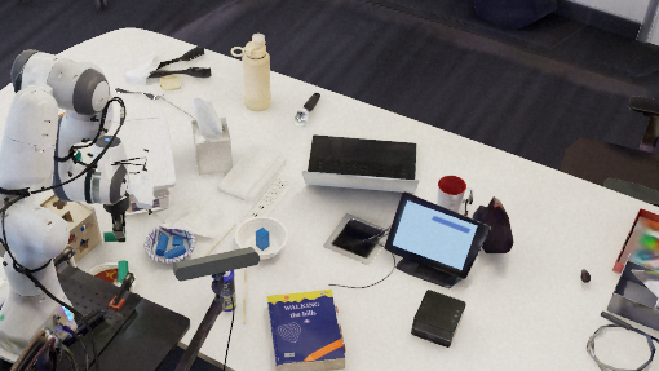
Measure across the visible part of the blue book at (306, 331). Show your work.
Actual span ≈ 18.7 cm
Edges: (272, 336), (340, 327)
Span in the image = √((340 - 272)² + (336 - 327)²) = 69 px
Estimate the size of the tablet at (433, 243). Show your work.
Actual span ≈ 26.1 cm
Edges: (391, 226), (475, 260)
Span in the image = √((475 - 391)² + (260 - 226)²) = 91 px
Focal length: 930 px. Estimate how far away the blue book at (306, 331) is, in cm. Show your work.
Depth = focal length · actual span / span in the image = 930 · 18.7 / 69 = 252.0 cm
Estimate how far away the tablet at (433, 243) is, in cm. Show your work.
Depth = focal length · actual span / span in the image = 930 · 26.1 / 91 = 266.7 cm
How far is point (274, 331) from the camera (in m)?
2.525
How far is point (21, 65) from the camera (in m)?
2.022
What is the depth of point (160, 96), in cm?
319.3
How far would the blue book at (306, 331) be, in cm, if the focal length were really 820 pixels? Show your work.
Depth = focal length · actual span / span in the image = 820 · 18.7 / 69 = 222.2 cm
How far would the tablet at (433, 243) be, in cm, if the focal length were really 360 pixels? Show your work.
Depth = focal length · actual span / span in the image = 360 · 26.1 / 91 = 103.3 cm
